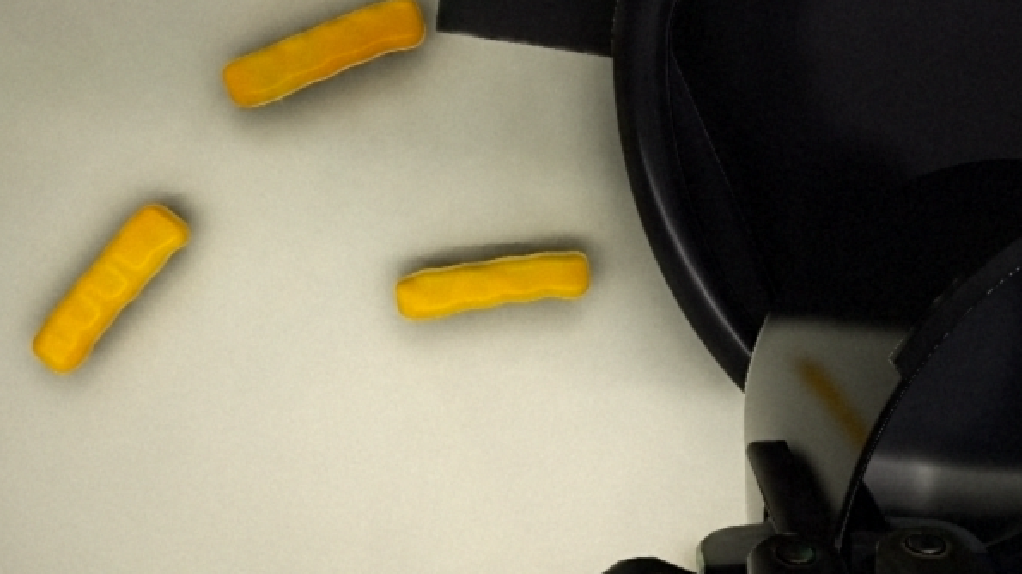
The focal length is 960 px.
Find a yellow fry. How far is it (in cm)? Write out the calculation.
Location: (112, 277)
Edges: (44, 362), (173, 213)
Size in pixels = √((173 − 44)² + (362 − 213)²) = 197 px
Actual size ≈ 5.3 cm
Depth = focal length × actual size ÷ size in pixels = 960 × 5.3 ÷ 197 = 25.8 cm
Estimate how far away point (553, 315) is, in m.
0.273
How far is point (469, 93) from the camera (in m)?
0.260
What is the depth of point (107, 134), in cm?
25.6
